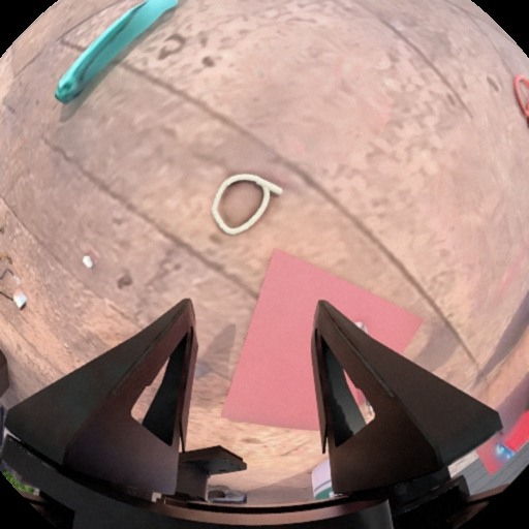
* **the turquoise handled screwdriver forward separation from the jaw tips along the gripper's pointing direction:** 4.4 inches
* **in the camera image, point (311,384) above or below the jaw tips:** below
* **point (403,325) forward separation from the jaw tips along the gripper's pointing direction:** 2.7 inches
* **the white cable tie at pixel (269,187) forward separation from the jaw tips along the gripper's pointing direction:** 3.9 inches
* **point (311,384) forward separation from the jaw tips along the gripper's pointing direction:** 2.0 inches
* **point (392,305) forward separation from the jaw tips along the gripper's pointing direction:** 3.0 inches
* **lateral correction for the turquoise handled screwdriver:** left by 6.0 inches
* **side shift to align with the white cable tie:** right by 0.4 inches
